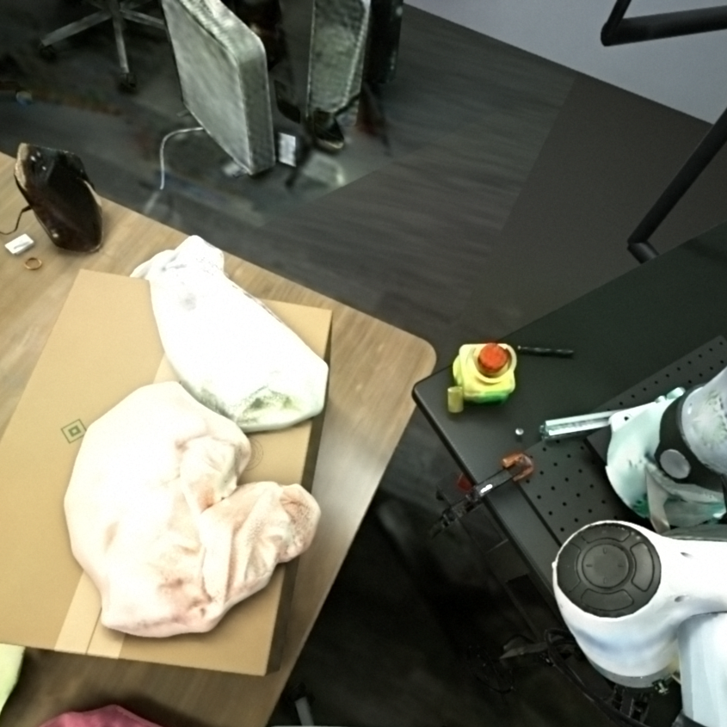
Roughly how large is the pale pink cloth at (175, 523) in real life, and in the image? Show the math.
Actual span ≈ 26.1 cm
Opposite edges: (90, 426), (241, 599)
Span in the image = √((241 - 90)² + (599 - 426)²) = 230 px
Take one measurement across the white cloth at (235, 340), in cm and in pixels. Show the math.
Actual span ≈ 15.3 cm
Opposite edges: (185, 388), (270, 309)
Span in the image = √((270 - 185)² + (388 - 309)²) = 116 px
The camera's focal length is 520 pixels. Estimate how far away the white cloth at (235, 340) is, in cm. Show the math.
Distance = focal length × actual span / span in the image = 520 × 15.3 / 116 = 68.6 cm
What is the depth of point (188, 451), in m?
0.565
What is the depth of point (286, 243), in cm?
203.0
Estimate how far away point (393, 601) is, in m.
1.514
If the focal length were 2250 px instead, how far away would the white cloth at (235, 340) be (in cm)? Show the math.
Distance = focal length × actual span / span in the image = 2250 × 15.3 / 116 = 296.8 cm
